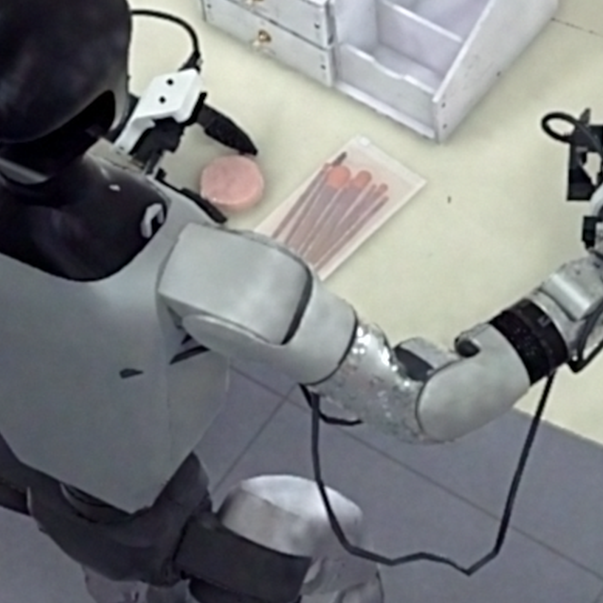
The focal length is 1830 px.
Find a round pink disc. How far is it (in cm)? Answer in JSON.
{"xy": [231, 186], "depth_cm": 162.5}
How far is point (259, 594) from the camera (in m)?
1.562
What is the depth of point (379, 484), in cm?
233.2
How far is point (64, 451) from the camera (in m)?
1.420
